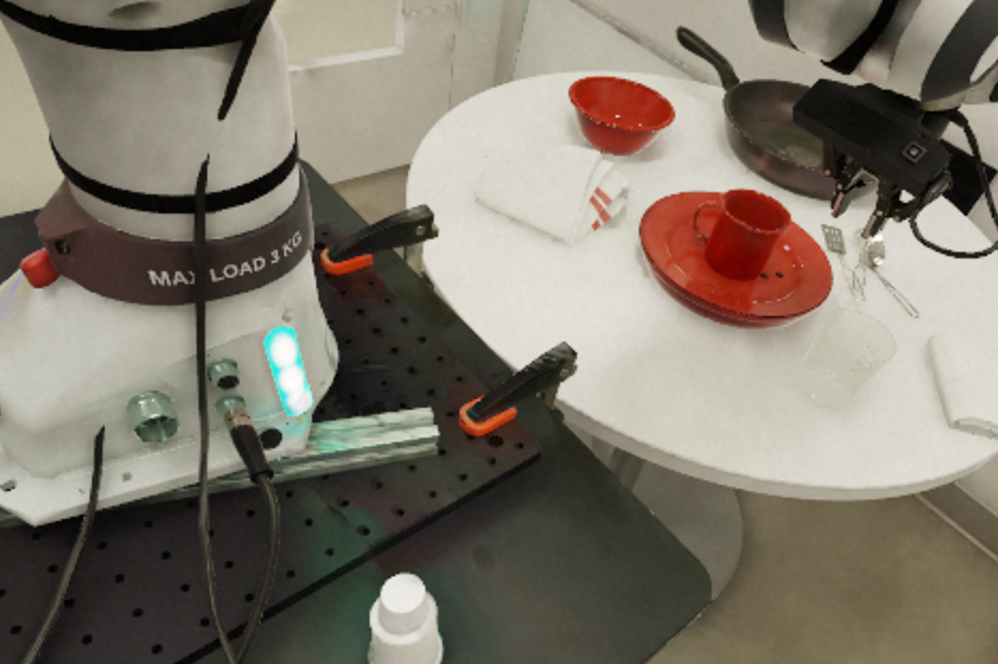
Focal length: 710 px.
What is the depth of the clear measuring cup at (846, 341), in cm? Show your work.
True size ~ 11.1 cm
Edge pixels: (801, 390), (871, 316)
Size in the image = sqrt((871 - 801)**2 + (390 - 316)**2) = 102 px
Distance from the camera = focal length * true size / size in the image = 710 * 11.1 / 102 = 77.3 cm
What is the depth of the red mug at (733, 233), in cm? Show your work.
True size ~ 11.3 cm
Edge pixels: (711, 268), (759, 192)
Size in the image = sqrt((759 - 711)**2 + (268 - 192)**2) = 90 px
Distance from the camera = focal length * true size / size in the image = 710 * 11.3 / 90 = 89.1 cm
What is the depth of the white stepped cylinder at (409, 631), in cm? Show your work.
True size ~ 3.5 cm
Edge pixels: (372, 631), (437, 631)
Size in the image = 437 - 372 = 65 px
Distance from the camera = focal length * true size / size in the image = 710 * 3.5 / 65 = 38.2 cm
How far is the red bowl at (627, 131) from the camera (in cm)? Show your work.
True size ~ 15.4 cm
Edge pixels: (574, 116), (675, 116)
Size in the image = 675 - 574 = 101 px
Distance from the camera = focal length * true size / size in the image = 710 * 15.4 / 101 = 108.3 cm
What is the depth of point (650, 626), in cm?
46.0
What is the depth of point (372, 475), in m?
0.480
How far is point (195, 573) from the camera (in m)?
0.414
